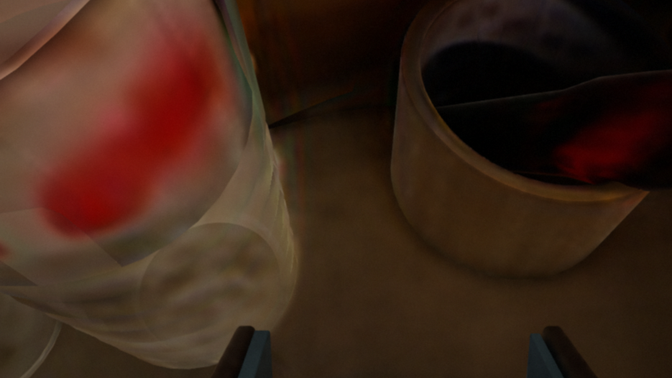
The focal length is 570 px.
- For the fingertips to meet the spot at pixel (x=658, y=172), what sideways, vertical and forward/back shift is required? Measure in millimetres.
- 62 mm to the right / 37 mm up / 26 mm forward
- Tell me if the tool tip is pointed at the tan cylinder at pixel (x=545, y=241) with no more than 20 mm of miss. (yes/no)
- no
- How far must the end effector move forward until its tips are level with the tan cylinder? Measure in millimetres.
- 49 mm
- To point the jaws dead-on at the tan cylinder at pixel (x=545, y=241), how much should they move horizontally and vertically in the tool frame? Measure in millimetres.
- 45 mm to the right / 10 mm up
